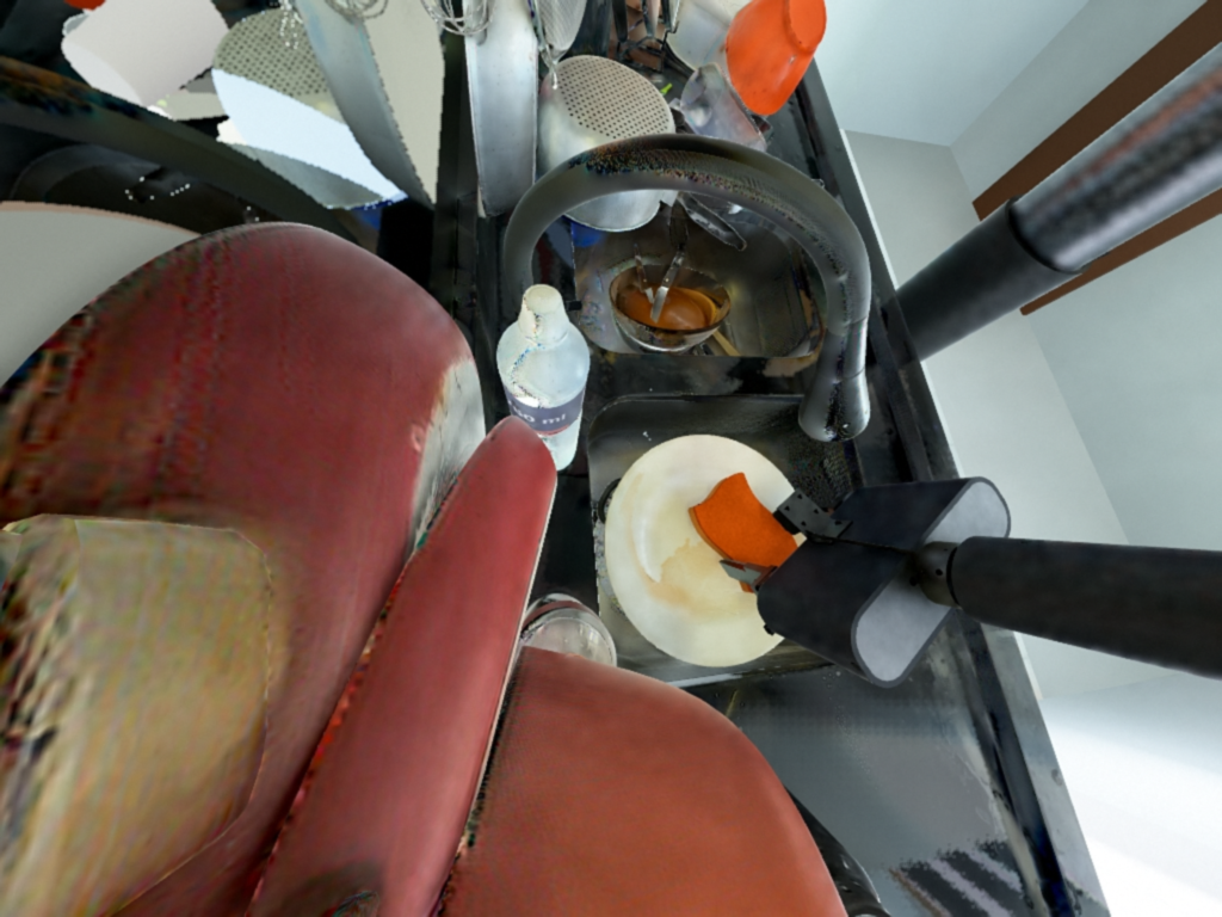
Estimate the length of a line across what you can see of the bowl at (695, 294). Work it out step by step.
Actual size ~ 18.6 cm
Edges: (612, 307), (730, 307)
Size in the image = 730 - 612 = 118 px
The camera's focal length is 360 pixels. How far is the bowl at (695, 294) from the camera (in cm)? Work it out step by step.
Distance = focal length * actual size / size in the image = 360 * 18.6 / 118 = 56.7 cm
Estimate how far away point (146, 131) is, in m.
0.069
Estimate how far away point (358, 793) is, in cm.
4.6
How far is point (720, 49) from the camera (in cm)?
60.1
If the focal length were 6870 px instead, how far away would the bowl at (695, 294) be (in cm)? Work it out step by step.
Distance = focal length * actual size / size in the image = 6870 * 18.6 / 118 = 1082.9 cm
